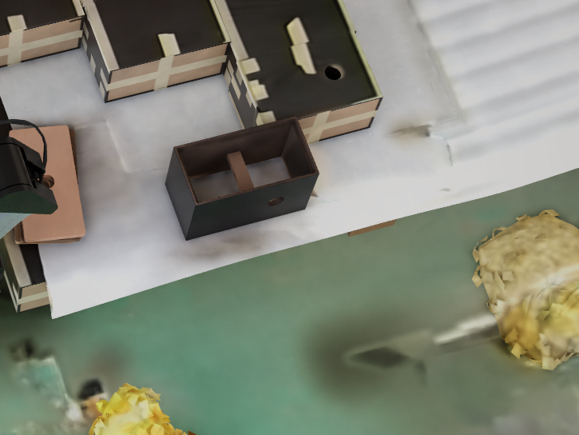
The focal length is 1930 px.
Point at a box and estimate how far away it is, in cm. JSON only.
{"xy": [321, 101], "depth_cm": 321.2}
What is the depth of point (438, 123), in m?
3.35
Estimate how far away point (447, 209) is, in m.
3.57
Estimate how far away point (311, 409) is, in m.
3.37
